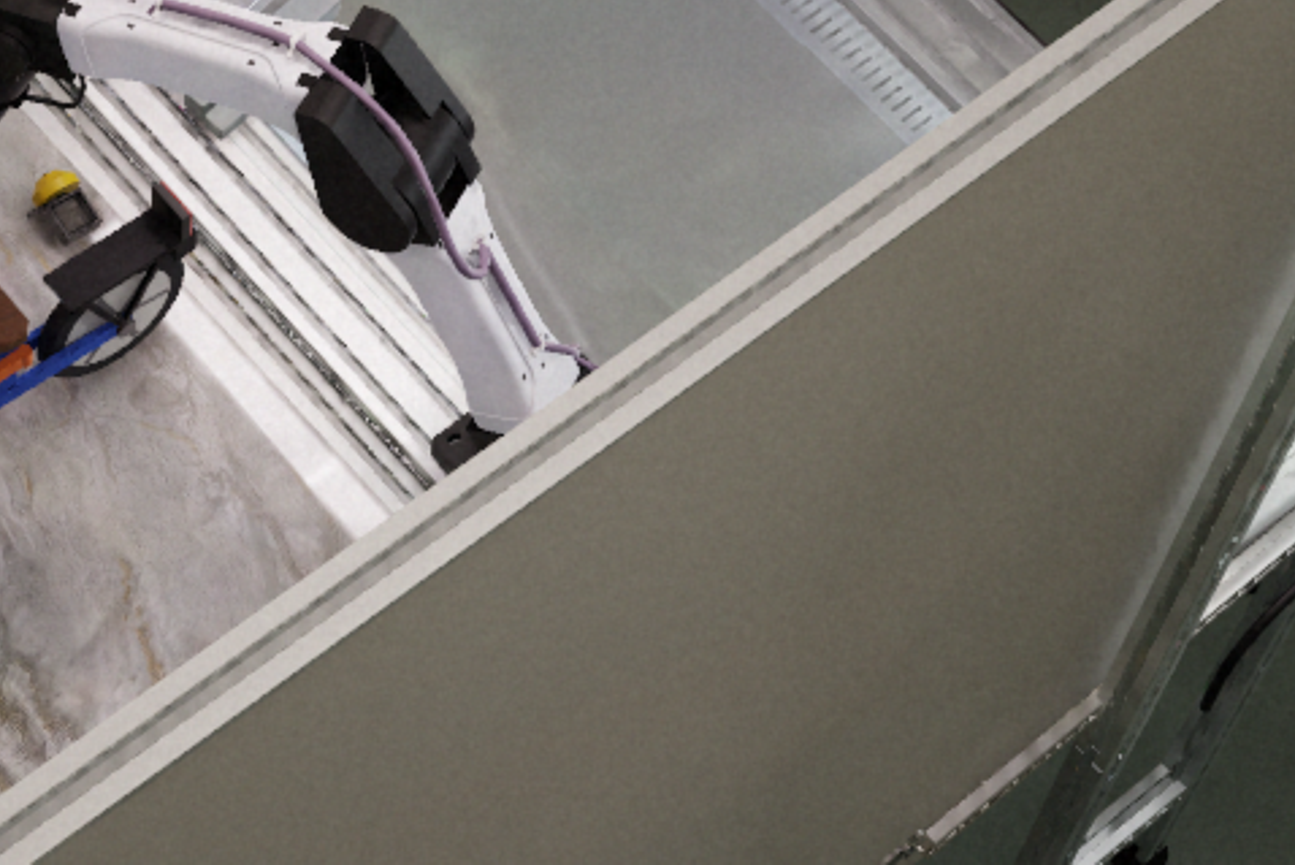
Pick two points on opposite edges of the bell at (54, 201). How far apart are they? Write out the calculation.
Actual span ≈ 5.2 cm
Opposite edges: (40, 177), (77, 241)
Span in pixels = √((77 − 40)² + (241 − 177)²) = 74 px
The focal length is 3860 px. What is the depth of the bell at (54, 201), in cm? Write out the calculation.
Distance from the camera = focal length × actual span / span in pixels = 3860 × 5.2 / 74 = 271.2 cm
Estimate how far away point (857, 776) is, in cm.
230.5
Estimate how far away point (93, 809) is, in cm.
145.0
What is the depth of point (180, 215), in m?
2.575
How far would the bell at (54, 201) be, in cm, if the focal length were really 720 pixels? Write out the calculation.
Distance from the camera = focal length × actual span / span in pixels = 720 × 5.2 / 74 = 50.6 cm
